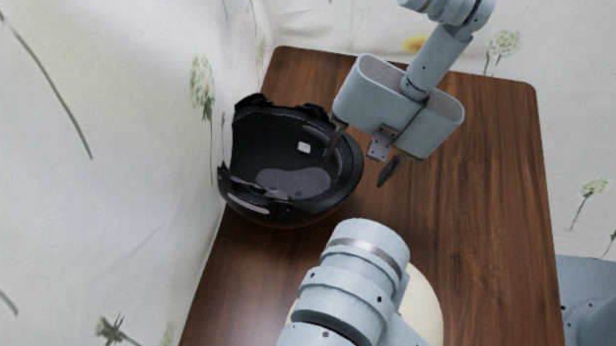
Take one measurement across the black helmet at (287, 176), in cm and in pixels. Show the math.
Actual size ≈ 22.5 cm
Edge pixels: (273, 227), (309, 102)
Size in the image = √((309 − 273)² + (227 − 102)²) = 130 px
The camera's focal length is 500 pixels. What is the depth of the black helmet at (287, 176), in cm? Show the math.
Depth = focal length × actual size ÷ size in the image = 500 × 22.5 ÷ 130 = 86.5 cm
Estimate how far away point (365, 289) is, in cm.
27.3
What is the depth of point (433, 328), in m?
0.662
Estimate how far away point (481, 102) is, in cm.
107.8
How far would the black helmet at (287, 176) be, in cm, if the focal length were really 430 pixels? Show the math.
Depth = focal length × actual size ÷ size in the image = 430 × 22.5 ÷ 130 = 74.4 cm
